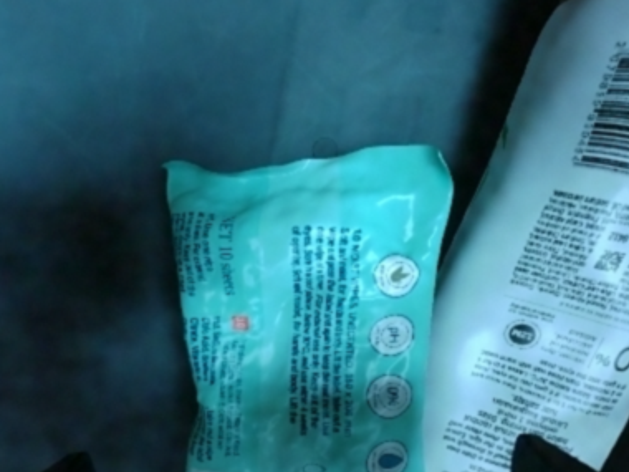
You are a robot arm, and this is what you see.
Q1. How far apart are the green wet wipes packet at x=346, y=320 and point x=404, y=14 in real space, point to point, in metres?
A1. Estimated: 0.092 metres.

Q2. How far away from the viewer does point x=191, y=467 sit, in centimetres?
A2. That's 12.1 centimetres.

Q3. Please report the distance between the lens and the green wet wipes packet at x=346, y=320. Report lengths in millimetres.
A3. Roughly 119 millimetres from the viewpoint.

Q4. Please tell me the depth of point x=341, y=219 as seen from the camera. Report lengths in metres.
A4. Depth: 0.116 metres.

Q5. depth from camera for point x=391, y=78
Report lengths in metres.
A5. Roughly 0.140 metres from the viewpoint.

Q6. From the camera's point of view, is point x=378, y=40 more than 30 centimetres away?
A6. no

